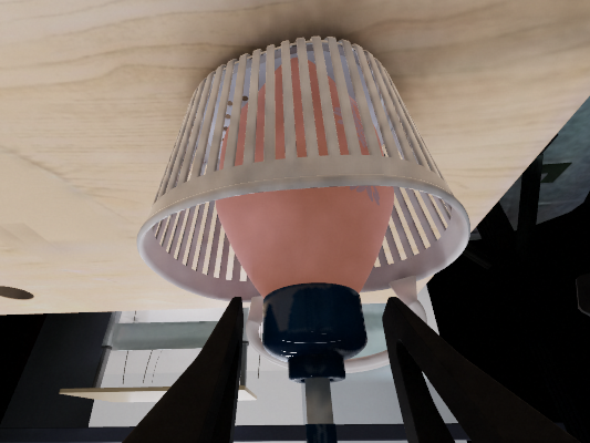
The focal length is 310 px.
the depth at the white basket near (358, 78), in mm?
130

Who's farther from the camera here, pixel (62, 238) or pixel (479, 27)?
pixel (62, 238)

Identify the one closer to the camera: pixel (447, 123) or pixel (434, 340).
pixel (434, 340)

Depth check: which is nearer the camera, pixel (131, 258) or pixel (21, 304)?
pixel (131, 258)

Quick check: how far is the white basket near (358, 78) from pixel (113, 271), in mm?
346

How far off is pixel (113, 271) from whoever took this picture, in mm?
351

